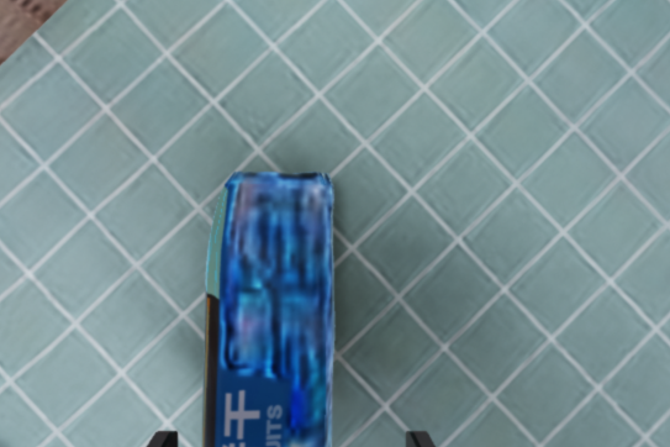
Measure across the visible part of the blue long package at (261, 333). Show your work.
Physical size ≈ 5.6 cm
Endpoints: (204, 332), (334, 335)
Size in pixels = √((334 - 204)² + (335 - 332)²) = 130 px
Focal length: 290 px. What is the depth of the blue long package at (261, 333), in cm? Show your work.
Depth = focal length × physical size / size in pixels = 290 × 5.6 / 130 = 12.5 cm
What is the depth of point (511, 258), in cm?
16.5
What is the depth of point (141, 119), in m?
0.165
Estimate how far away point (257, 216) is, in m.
0.124
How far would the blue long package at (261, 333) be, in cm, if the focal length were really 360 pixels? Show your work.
Depth = focal length × physical size / size in pixels = 360 × 5.6 / 130 = 15.5 cm
